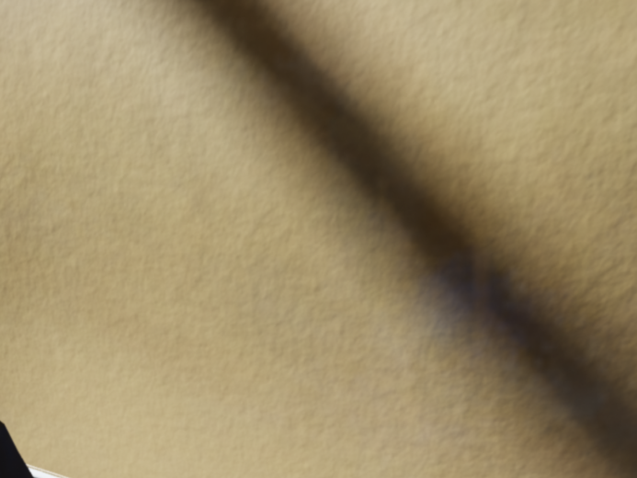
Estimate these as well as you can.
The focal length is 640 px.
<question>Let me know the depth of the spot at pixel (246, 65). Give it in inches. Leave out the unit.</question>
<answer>7.3</answer>
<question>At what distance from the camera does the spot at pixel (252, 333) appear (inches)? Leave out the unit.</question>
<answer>8.1</answer>
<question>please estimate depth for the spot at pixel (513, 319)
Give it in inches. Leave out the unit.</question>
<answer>6.9</answer>
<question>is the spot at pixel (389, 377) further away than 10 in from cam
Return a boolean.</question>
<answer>false</answer>
